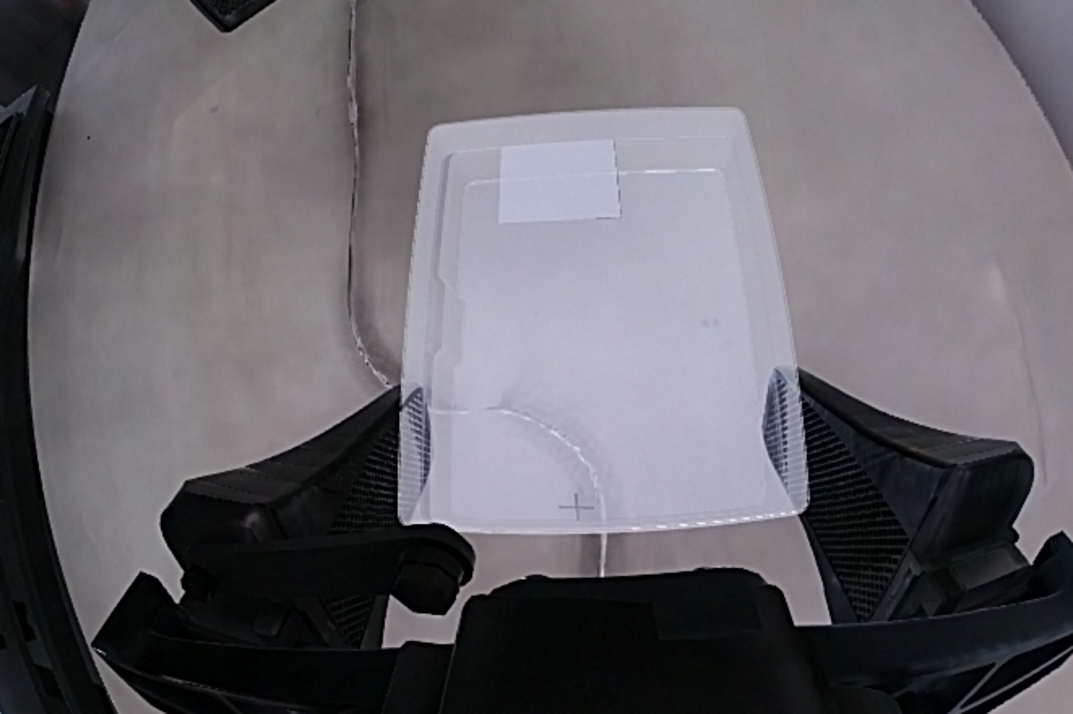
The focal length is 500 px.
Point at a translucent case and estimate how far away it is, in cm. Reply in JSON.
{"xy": [593, 364], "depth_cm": 10.8}
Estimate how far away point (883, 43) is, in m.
0.227
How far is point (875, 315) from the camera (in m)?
0.191
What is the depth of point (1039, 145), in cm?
21.6
